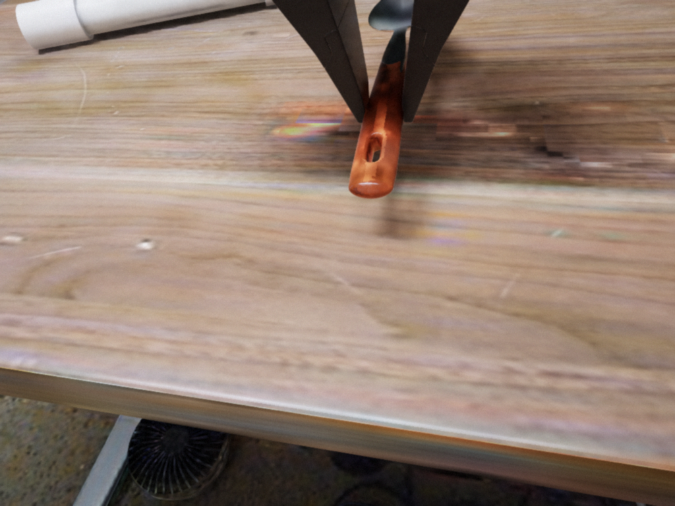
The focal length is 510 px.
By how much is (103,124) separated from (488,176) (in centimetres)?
22.7

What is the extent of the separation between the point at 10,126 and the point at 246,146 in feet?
0.546

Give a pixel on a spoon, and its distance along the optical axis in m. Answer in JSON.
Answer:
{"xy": [394, 14], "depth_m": 0.309}

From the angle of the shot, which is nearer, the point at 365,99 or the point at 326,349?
the point at 326,349

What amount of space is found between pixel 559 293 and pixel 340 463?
94.6cm

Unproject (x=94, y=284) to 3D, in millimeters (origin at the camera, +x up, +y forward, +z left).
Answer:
(-13, 207, 98)

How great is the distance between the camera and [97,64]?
1.235ft

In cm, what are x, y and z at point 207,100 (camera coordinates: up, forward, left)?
(9.4, 31.3, 8.0)

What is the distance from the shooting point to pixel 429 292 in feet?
0.598

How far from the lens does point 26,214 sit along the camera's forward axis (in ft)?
0.814

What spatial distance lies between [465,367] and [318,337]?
49 millimetres

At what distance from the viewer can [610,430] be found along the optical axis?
14.0cm

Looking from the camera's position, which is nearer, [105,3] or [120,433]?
[105,3]

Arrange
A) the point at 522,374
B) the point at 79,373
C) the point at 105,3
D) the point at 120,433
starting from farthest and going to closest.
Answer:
the point at 120,433 → the point at 105,3 → the point at 79,373 → the point at 522,374

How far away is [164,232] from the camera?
0.739 ft

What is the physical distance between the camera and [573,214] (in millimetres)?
202

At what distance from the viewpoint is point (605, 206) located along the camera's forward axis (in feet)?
0.667

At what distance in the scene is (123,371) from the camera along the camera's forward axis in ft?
0.569
